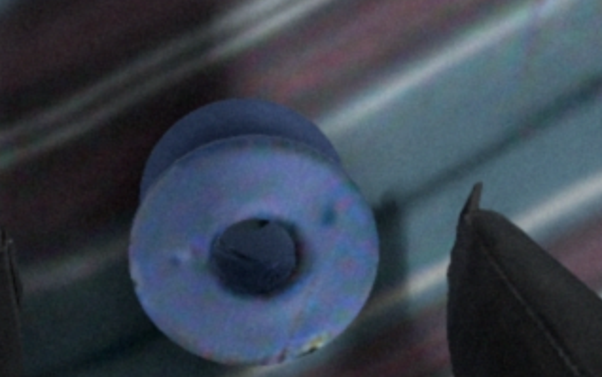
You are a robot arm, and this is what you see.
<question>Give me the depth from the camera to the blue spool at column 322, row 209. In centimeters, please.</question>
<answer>Roughly 10.3 cm.</answer>
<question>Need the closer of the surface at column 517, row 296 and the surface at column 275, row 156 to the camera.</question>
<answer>The surface at column 517, row 296 is closer.</answer>
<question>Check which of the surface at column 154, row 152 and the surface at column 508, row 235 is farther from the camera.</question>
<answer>The surface at column 154, row 152.</answer>
